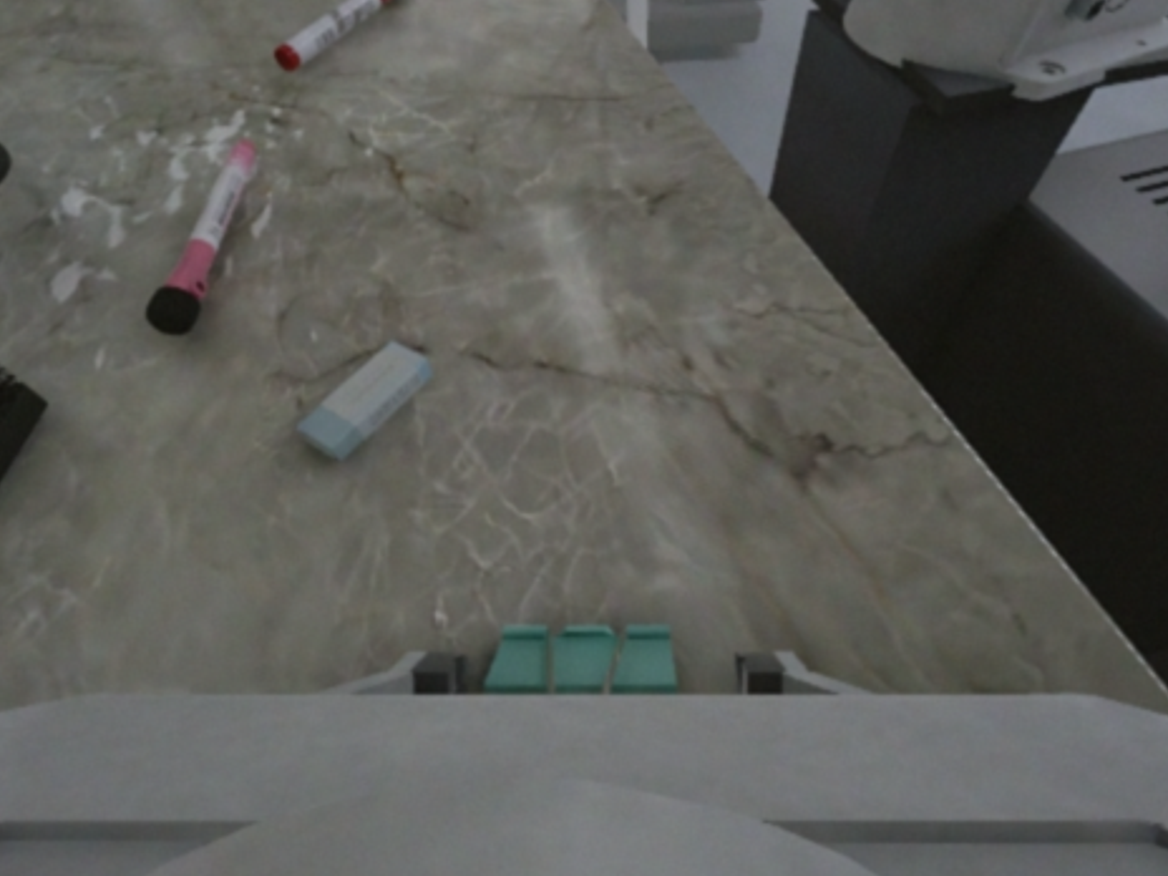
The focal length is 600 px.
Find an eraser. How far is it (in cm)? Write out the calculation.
Pixel: (318, 429)
Edges: (314, 445), (418, 355)
Size in pixels = √((418 - 314)² + (445 - 355)²) = 138 px
Real size ≈ 5.1 cm
Distance = focal length × real size / size in pixels = 600 × 5.1 / 138 = 22.2 cm
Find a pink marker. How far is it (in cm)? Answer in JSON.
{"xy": [235, 164], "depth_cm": 31.0}
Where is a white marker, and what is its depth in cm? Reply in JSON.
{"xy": [318, 33], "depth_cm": 39.0}
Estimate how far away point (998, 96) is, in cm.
35.8
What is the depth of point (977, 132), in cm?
39.4
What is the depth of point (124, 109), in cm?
36.1
